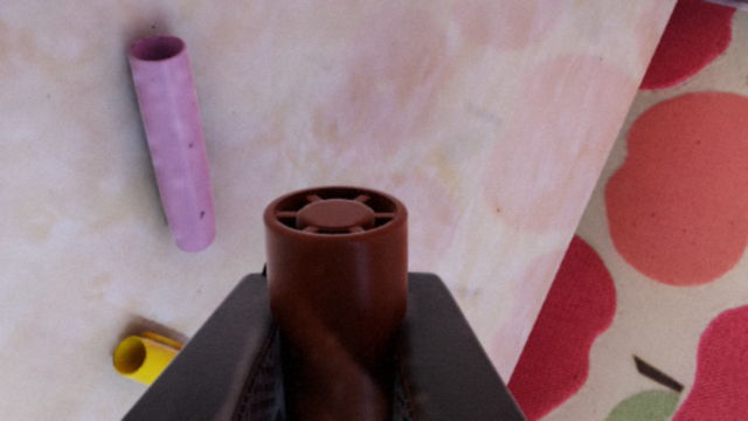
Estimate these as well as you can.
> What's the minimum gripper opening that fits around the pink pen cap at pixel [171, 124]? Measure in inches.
0.5 in.
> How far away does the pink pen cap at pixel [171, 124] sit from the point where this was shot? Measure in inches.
7.5 in.
